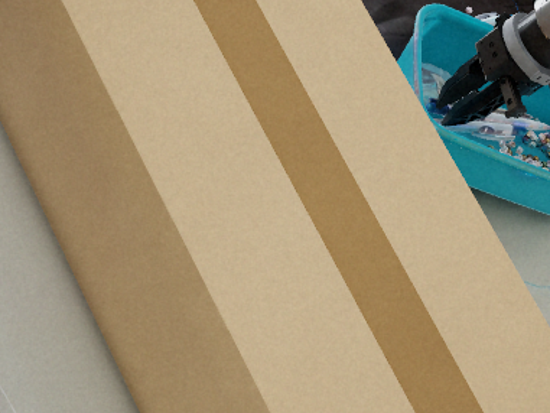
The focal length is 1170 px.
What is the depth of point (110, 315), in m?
0.773
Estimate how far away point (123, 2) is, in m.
0.745
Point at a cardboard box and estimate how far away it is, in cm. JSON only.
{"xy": [354, 400], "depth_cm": 68.8}
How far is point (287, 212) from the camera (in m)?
0.731
